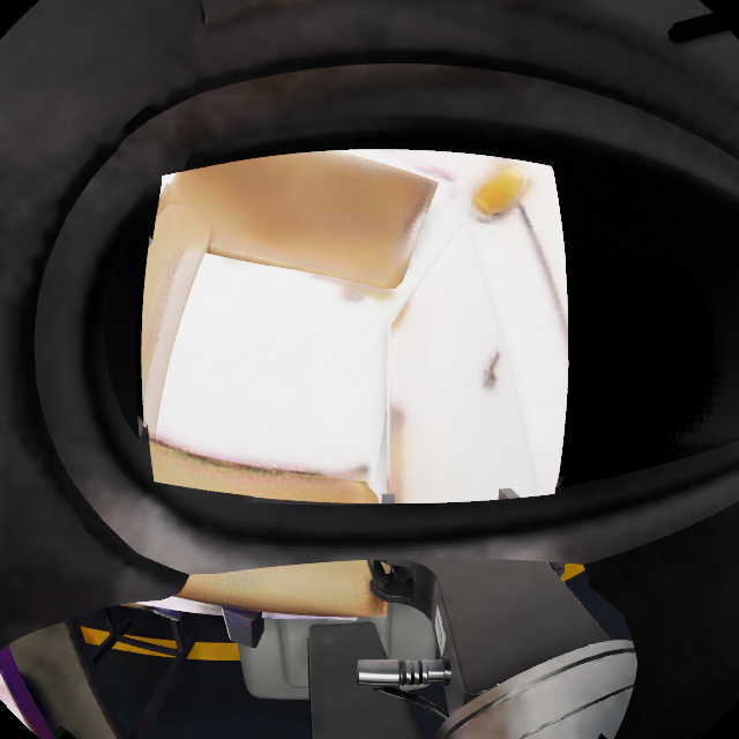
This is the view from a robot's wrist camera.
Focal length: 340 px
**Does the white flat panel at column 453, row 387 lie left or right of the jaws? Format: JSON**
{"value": "right"}

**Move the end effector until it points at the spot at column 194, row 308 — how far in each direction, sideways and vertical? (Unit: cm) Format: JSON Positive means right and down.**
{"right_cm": -23.1, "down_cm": -14.6}

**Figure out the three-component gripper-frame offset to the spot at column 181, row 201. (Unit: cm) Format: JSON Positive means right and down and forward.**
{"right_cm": -27.6, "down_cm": -28.4, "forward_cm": 12.4}

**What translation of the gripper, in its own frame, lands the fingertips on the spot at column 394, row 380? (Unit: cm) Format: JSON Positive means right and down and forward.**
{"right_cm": -2.9, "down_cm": -7.4, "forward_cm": 13.7}

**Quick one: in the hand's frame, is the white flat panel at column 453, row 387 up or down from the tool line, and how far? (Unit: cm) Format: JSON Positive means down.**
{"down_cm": -6.6}

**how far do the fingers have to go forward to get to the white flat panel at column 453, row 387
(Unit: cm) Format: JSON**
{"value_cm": 15.5}

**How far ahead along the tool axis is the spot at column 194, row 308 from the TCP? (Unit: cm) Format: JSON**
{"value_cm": 11.1}

